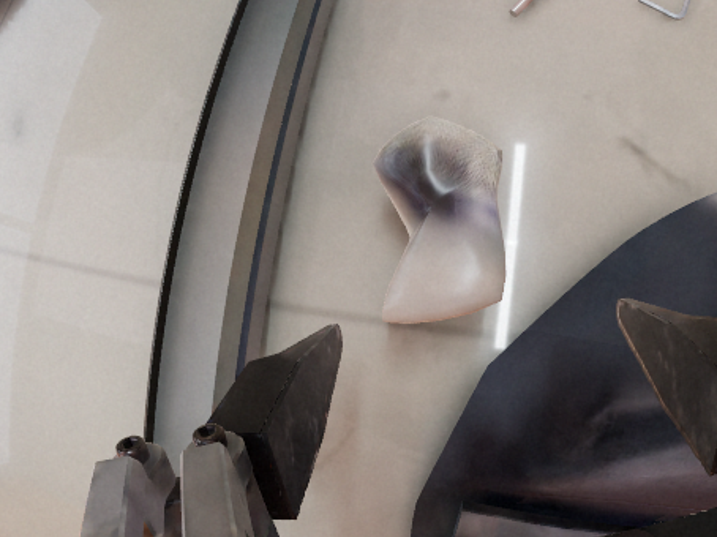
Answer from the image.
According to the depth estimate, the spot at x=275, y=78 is 198 mm from the camera.
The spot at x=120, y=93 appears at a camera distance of 274 mm.
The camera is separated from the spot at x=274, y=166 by 215 mm.
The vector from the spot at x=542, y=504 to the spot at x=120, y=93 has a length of 322 mm.
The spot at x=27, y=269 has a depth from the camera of 271 mm.
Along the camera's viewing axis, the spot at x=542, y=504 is 192 mm out.
